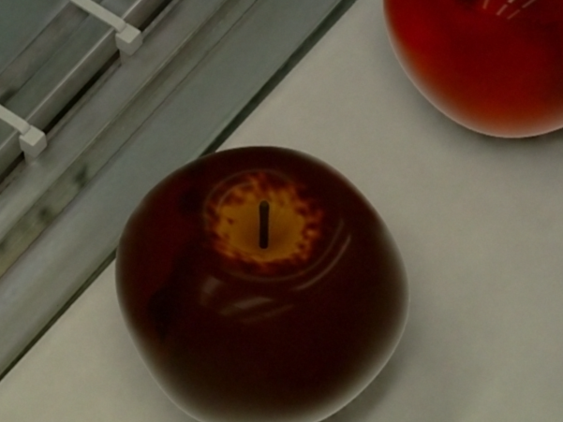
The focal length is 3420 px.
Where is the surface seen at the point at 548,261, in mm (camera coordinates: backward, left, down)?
(-1001, -78, 15)

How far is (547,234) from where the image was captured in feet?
3.30

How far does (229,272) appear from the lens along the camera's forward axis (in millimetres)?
905

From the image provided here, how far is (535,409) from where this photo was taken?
97.5cm

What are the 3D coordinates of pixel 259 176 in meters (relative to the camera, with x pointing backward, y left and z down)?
(-0.927, 0.006, -0.009)

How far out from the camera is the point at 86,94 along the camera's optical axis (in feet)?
3.49

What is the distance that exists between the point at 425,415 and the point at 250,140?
0.353 ft

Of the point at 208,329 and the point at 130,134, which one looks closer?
the point at 208,329

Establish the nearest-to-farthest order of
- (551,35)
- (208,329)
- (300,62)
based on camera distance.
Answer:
(208,329) → (551,35) → (300,62)

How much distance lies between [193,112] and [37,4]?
2.36 inches

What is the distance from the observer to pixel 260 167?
92.8 cm

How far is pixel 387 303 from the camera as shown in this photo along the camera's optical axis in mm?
923

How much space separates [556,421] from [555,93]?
0.308 ft

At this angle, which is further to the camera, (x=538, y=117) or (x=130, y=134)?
(x=130, y=134)

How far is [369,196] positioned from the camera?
3.330ft

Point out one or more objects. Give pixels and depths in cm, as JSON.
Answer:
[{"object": "dark red apple", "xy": [220, 283], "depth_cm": 90.4}]

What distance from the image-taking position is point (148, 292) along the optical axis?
914 millimetres
